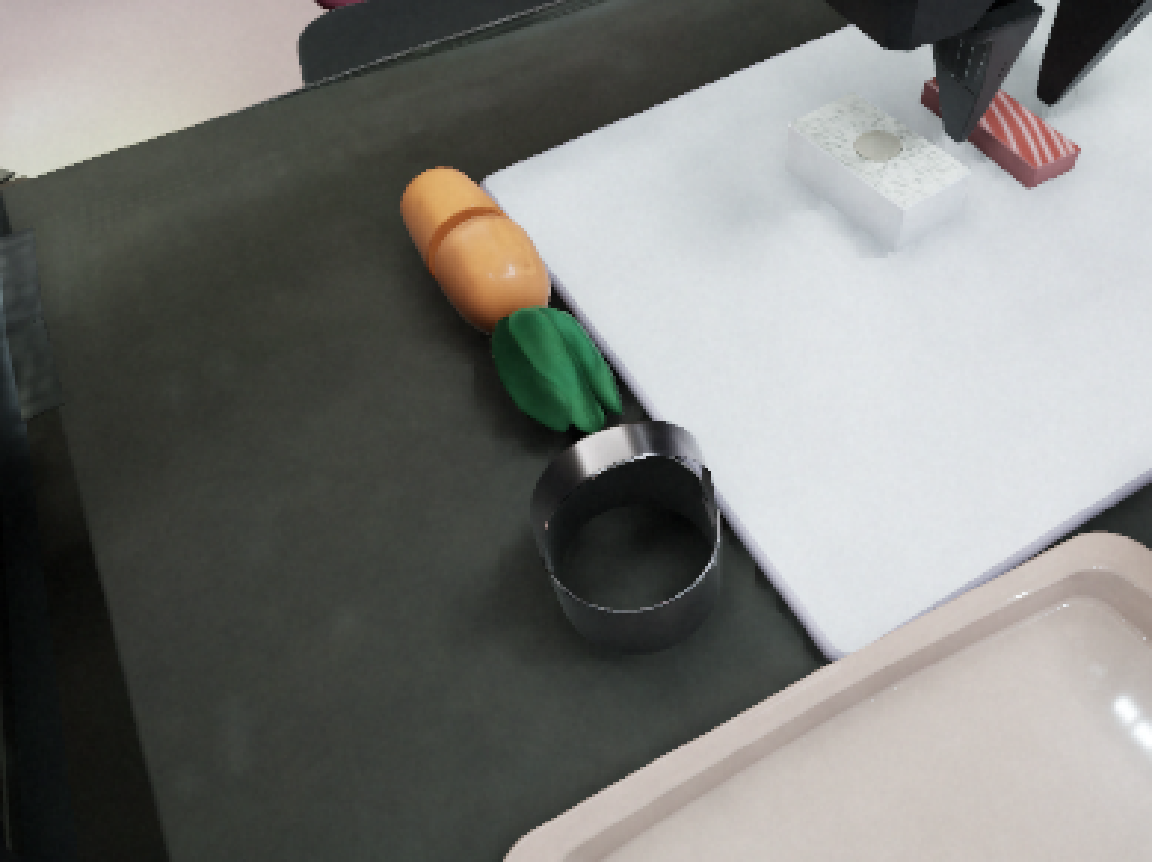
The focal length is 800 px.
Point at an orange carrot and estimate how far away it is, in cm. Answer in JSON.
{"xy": [516, 306], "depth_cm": 30.1}
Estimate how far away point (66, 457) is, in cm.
31.1
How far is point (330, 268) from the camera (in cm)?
35.6
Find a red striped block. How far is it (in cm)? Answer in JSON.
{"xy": [1017, 140], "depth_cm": 34.0}
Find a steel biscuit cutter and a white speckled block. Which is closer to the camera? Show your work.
Steel biscuit cutter: at (590, 493), depth ≈ 26.4 cm
White speckled block: at (881, 155), depth ≈ 32.2 cm
Compare the depths: 26.4 < 32.2
Answer: steel biscuit cutter
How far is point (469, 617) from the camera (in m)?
0.261
